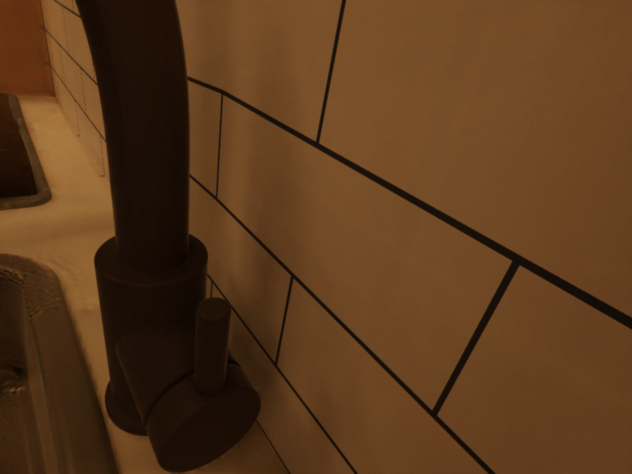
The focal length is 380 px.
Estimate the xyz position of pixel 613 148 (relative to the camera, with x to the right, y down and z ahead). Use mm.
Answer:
(35, -10, 44)

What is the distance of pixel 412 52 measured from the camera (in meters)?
0.06

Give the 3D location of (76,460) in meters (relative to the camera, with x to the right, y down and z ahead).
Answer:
(-0.075, 0.070, 0.117)

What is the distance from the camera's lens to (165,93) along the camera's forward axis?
8.5 cm

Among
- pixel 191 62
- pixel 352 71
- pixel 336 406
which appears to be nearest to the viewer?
pixel 352 71

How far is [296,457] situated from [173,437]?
2.01 inches

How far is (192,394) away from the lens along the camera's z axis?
9.2 cm

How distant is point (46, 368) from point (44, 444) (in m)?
0.05

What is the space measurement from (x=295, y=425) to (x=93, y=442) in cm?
6.6

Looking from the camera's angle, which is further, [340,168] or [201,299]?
[201,299]

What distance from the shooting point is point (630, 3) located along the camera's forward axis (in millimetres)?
41

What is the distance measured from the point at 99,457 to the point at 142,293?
6.1 cm

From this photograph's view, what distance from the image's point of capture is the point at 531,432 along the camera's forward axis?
0.06 meters

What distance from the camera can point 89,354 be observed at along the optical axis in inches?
6.15

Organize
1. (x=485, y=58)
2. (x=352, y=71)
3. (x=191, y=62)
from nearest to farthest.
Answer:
(x=485, y=58) → (x=352, y=71) → (x=191, y=62)

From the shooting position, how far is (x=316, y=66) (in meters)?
0.08

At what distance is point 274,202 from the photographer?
0.11 m

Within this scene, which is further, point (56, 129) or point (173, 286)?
point (56, 129)

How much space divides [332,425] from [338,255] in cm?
5.0

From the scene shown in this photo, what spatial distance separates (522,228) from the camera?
5.4cm

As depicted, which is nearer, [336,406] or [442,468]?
[442,468]

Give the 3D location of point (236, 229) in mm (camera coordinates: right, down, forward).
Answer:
(-27, -3, 128)

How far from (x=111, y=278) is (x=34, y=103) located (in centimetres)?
43.6
